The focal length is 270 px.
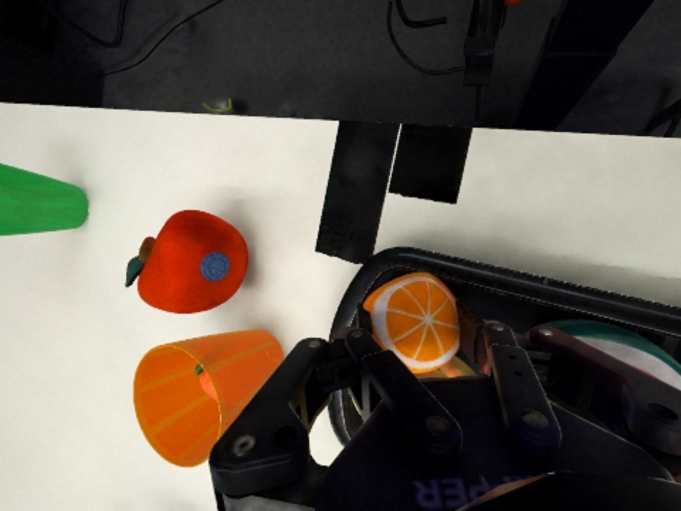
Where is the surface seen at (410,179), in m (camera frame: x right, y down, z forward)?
(0.054, -0.055, 0.192)

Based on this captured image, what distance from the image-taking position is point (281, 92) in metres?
1.172

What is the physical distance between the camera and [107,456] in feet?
1.206

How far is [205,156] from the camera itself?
27.8 cm

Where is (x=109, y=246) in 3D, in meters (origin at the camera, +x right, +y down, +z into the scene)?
(-0.259, -0.011, 0.348)

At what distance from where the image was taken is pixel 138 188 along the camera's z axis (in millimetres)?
322

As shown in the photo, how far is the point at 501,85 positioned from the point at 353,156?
914 mm

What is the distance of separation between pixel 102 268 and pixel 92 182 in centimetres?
10.2

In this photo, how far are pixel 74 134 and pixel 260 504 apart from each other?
469 mm

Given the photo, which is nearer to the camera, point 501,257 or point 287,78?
point 501,257

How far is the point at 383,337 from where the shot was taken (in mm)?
142

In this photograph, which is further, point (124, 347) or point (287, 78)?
point (287, 78)

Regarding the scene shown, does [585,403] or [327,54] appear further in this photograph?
[327,54]

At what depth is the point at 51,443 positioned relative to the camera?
42.2 cm

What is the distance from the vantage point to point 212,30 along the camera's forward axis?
1323mm

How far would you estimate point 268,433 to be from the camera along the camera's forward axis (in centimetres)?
7.4

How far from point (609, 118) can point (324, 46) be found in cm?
100.4
